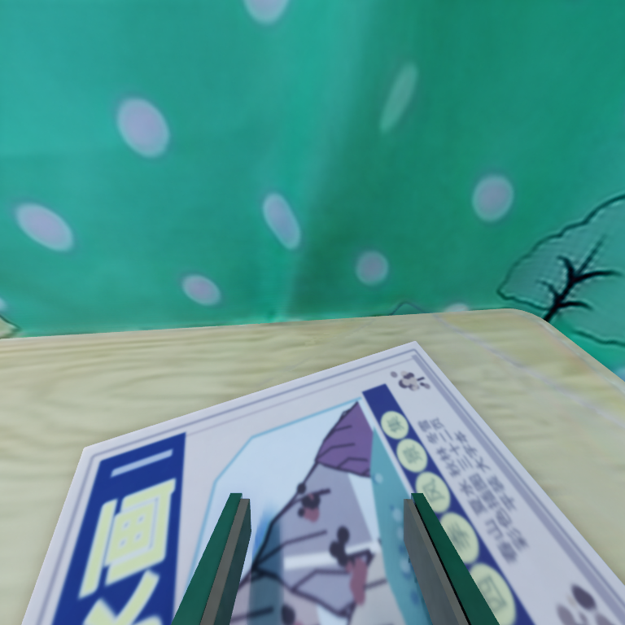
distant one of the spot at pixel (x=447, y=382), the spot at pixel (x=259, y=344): The spot at pixel (x=259, y=344).
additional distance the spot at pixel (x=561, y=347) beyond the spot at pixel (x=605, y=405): 3.5 centimeters.
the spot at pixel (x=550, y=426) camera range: 13.5 centimeters.
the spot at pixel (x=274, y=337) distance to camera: 19.0 centimeters.
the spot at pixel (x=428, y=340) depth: 18.5 centimeters.
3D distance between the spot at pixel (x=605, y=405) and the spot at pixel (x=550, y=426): 4.4 centimeters.
